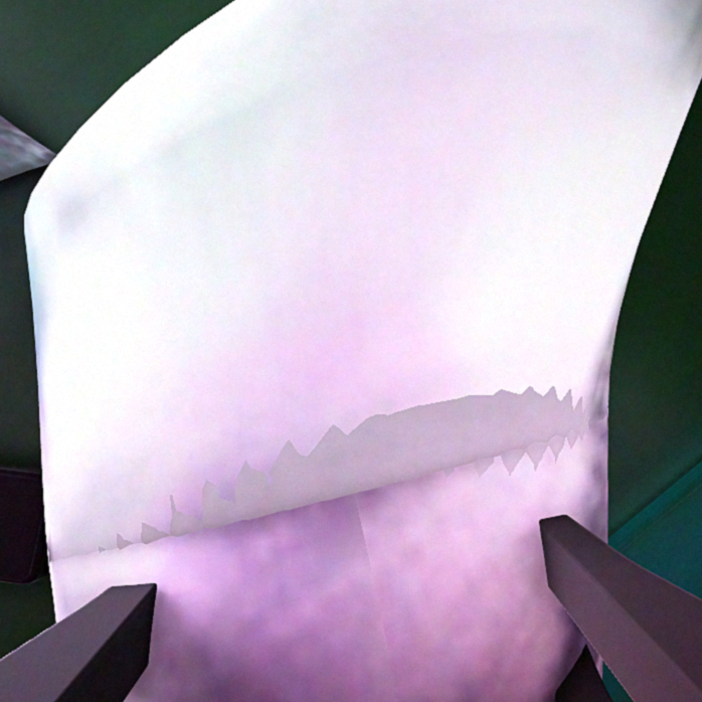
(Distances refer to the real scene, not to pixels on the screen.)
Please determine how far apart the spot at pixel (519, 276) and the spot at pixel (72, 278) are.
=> roughly 54 millimeters
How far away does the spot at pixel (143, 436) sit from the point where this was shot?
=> roughly 76 millimeters
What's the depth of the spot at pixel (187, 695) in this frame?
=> roughly 76 millimeters
